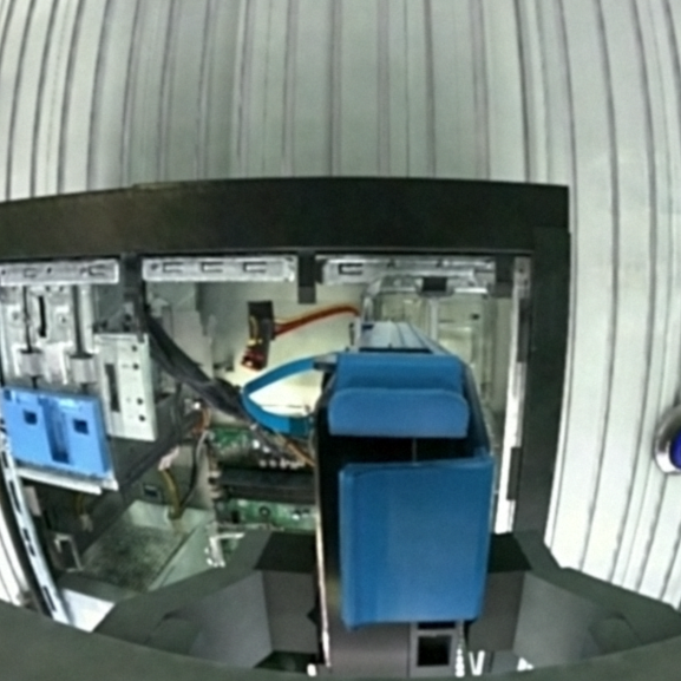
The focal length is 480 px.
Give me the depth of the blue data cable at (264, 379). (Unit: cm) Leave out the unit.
27.3
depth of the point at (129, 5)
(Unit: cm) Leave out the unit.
36.2
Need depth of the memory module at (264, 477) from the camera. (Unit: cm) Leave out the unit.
39.3
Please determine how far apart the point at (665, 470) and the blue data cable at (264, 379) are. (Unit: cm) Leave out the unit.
38.5
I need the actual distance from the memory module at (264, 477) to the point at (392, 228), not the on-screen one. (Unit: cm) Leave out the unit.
26.3
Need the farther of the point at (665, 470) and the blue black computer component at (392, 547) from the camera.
point at (665, 470)
